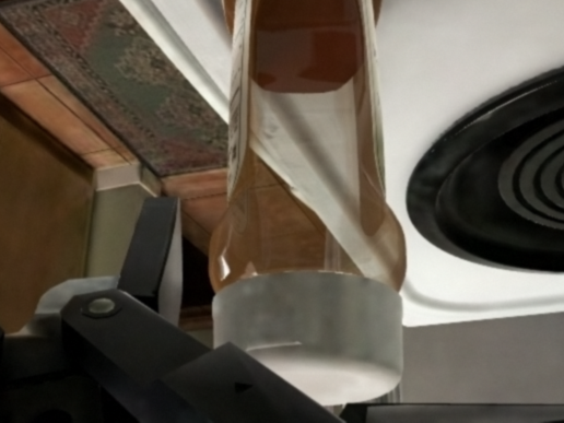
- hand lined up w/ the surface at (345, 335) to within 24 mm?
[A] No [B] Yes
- A
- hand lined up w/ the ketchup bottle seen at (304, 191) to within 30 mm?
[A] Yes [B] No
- A
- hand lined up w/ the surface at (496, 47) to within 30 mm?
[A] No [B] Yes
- A
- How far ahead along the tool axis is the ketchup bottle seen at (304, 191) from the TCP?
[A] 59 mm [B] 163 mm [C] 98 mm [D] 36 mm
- D
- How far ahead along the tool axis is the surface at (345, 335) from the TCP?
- 16 mm.
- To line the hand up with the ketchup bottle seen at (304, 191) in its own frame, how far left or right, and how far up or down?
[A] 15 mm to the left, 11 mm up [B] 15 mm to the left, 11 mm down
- B
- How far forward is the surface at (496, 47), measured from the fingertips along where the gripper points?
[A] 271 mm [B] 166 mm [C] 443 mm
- B
